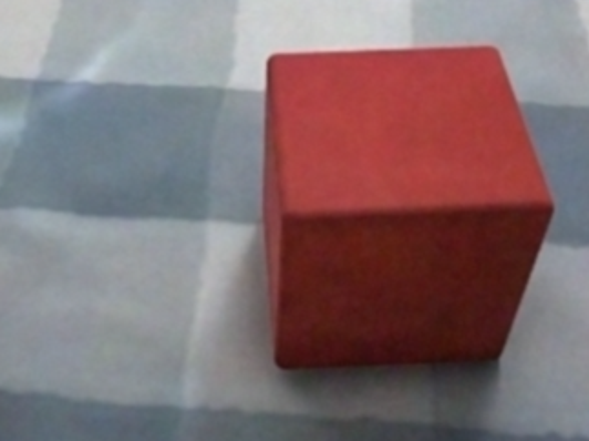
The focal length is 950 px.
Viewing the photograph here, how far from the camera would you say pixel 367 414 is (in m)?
0.201

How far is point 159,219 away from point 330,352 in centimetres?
6.1

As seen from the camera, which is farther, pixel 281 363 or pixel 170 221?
pixel 170 221

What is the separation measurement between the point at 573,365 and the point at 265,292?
7.1cm

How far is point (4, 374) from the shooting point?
0.204 meters

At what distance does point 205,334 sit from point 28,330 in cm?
4.0

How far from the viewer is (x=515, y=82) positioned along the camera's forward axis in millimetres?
277

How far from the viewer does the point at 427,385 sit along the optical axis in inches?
8.11

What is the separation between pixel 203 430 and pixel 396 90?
0.081 meters

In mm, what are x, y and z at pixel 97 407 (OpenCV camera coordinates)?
(-42, 40, 199)

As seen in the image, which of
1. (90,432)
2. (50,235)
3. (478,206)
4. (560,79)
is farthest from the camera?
(560,79)

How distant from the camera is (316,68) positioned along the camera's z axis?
7.84 inches

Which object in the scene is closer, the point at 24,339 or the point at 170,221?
the point at 24,339

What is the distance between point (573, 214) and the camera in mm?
242

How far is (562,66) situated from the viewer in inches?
11.15

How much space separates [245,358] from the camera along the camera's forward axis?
209mm

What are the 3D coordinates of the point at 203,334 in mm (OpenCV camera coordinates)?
(-21, 26, 213)
